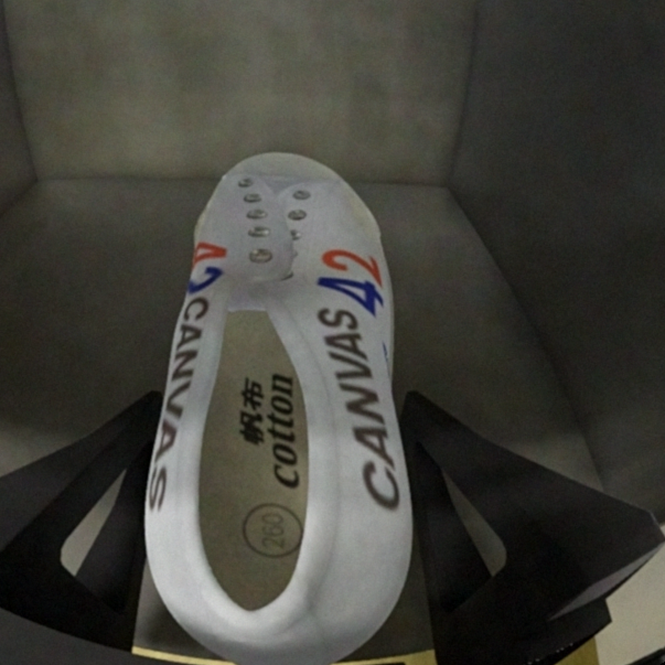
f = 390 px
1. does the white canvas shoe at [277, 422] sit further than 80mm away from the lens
yes
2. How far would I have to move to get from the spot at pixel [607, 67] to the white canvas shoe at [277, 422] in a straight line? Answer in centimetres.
Estimated: 19.3cm.
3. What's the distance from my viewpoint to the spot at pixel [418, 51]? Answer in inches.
That's 8.8in.
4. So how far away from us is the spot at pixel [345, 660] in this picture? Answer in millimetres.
I'd say 97mm.
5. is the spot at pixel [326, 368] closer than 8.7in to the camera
yes
